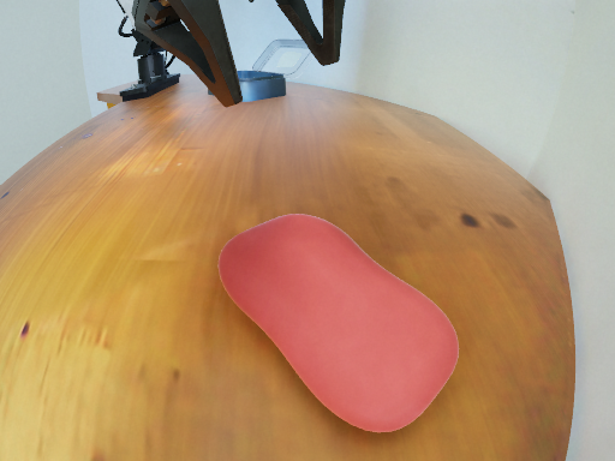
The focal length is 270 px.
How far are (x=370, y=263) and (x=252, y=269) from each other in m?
0.039

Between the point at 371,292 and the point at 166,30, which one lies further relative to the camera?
the point at 166,30

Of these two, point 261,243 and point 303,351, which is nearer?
point 303,351

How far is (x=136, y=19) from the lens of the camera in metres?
0.090

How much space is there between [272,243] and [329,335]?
3.9 centimetres

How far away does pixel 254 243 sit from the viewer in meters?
0.091

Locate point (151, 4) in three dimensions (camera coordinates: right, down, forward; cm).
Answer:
(-6.8, -9.9, 7.3)

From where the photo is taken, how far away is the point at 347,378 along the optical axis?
5.7 centimetres

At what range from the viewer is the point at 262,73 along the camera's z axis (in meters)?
0.398

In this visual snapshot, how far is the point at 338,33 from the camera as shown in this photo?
13.0cm

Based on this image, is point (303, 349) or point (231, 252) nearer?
point (303, 349)

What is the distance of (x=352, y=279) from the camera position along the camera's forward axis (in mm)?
82

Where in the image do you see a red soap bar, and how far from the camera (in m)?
(350,305), 0.073 m

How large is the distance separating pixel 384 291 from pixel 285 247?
36 mm

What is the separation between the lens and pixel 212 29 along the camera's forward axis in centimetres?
8.4

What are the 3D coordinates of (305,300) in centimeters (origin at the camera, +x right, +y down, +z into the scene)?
(-0.1, 2.0, 7.3)

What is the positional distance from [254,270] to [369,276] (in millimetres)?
36

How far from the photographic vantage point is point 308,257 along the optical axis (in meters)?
0.088
